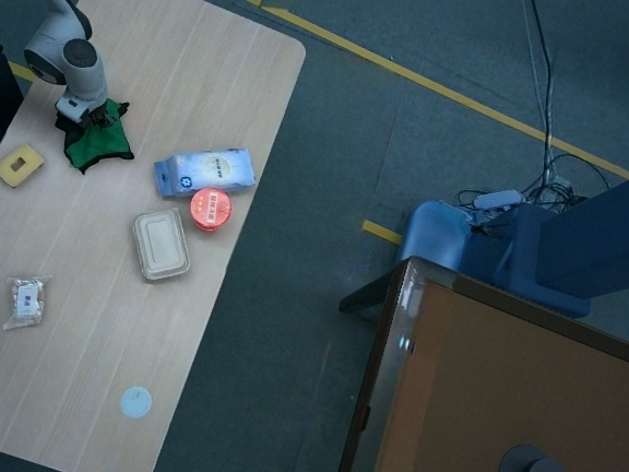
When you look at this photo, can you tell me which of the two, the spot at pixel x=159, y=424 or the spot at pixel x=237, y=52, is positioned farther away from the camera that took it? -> The spot at pixel x=237, y=52 lies farther out.
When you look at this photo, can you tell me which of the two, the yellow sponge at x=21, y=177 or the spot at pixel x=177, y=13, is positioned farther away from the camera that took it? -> The spot at pixel x=177, y=13 lies farther out.
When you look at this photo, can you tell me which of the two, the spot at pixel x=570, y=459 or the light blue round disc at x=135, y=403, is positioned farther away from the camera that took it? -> The spot at pixel x=570, y=459 lies farther out.
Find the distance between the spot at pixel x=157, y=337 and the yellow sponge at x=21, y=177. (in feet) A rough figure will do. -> Around 2 feet, point to point.
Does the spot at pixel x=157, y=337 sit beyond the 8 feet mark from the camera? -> No
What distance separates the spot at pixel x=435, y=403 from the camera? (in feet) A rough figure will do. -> Estimated at 5 feet.
